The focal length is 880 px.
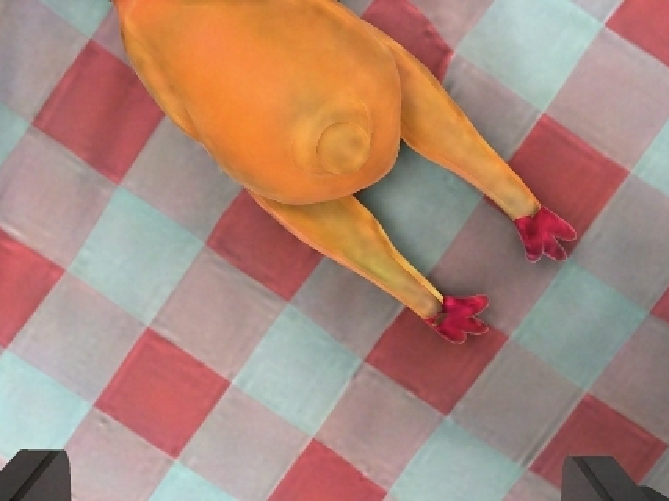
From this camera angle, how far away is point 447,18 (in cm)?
33.4

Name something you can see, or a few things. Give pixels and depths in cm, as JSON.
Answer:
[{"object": "orange rubber chicken", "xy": [296, 146], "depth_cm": 28.2}]

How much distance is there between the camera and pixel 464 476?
14.41 inches

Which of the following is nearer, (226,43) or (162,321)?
(226,43)

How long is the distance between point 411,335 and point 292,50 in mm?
133

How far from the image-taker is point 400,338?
0.356 m

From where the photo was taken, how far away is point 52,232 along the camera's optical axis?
13.70 inches

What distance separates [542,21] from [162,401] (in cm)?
21.3

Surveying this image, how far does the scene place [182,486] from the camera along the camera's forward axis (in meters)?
0.367

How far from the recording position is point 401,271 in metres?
0.325

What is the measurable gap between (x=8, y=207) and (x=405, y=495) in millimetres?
199

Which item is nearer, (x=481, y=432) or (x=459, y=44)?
(x=459, y=44)

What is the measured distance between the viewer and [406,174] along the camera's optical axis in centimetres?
34.4

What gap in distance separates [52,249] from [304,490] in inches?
5.63

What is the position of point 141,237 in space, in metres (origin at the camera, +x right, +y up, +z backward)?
(-0.077, 0.005, -0.348)

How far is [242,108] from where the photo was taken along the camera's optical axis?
0.280m

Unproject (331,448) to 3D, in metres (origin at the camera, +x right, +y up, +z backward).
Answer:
(-0.001, -0.082, -0.364)

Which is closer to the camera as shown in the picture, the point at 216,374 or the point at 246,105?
the point at 246,105
